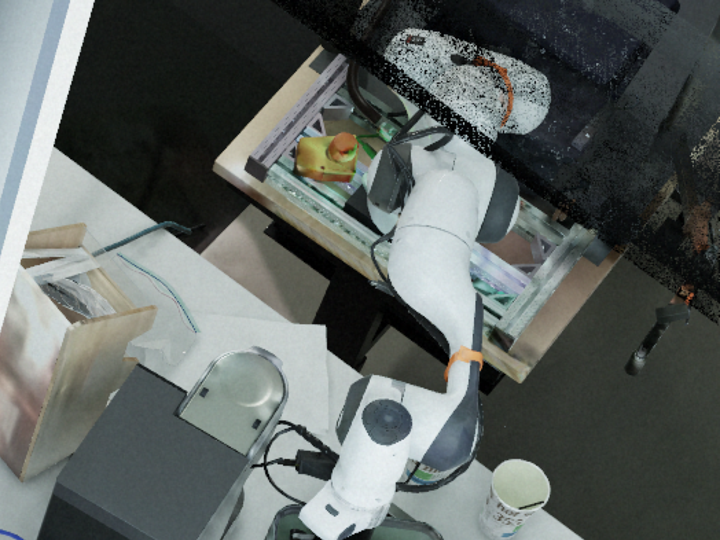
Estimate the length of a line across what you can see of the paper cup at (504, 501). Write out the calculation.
Physical size ≈ 12.6 cm
Edge pixels: (480, 526), (538, 468)
Size in the image = √((538 − 480)² + (526 − 468)²) = 82 px
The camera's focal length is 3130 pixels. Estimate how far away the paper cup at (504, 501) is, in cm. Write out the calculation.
Distance from the camera = focal length × physical size ÷ size in the image = 3130 × 12.6 ÷ 82 = 481.0 cm
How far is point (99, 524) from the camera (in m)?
4.153
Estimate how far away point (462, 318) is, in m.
4.238
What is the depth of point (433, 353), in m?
5.317
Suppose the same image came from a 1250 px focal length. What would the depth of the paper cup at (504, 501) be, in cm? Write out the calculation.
Distance from the camera = focal length × physical size ÷ size in the image = 1250 × 12.6 ÷ 82 = 192.1 cm
